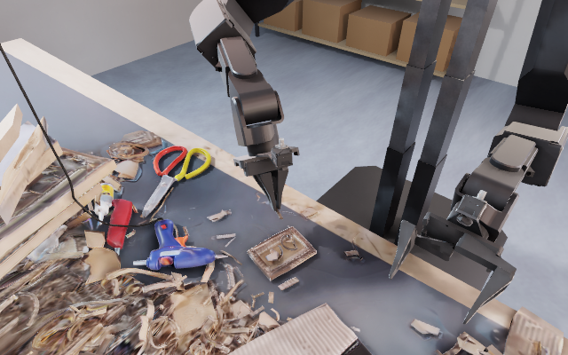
Question: Does the camera see the blue hot glue gun located at (x=173, y=246) from a shorter distance than the brown scrap located at (x=129, y=155)? Answer in JSON.
Answer: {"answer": true}

Question: Quick one: depth of point (x=231, y=45), in meters? Answer in JSON.
Answer: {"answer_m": 0.689}

Question: What is the range offset of point (x=360, y=144) behind point (x=95, y=180), in meters? Answer in JSON.
Answer: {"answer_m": 1.498}

Question: Say the depth of point (x=427, y=265). [meters] Answer in JSON.
Answer: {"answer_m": 0.621}

Question: What distance is point (x=258, y=342) from the camera at, in meters? Answer in JSON.
Answer: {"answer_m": 0.503}

Question: depth of point (x=430, y=78)
[meters] Answer in JSON.
Answer: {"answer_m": 0.951}

Question: 0.7 m — is point (x=415, y=179) closer than that to the camera? Answer in JSON.
Answer: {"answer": false}

